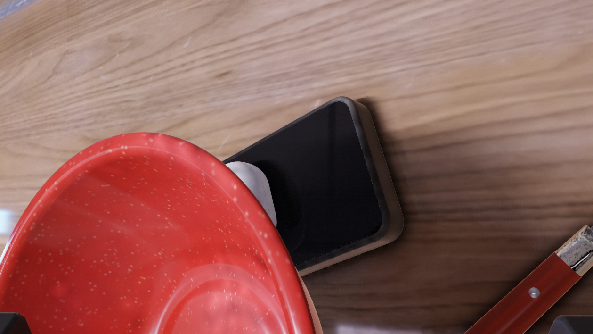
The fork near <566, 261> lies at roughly 22.5 centimeters from the camera.
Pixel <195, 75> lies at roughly 39.0 centimeters from the camera.
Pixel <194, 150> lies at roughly 16.1 centimeters from the camera.
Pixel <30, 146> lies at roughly 51.1 centimeters from the camera.
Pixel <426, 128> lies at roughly 28.0 centimeters from the camera.
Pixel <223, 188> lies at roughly 15.1 centimeters from the camera.
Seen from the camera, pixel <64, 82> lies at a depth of 49.3 centimeters.
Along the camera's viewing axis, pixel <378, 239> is 26.7 centimeters out.
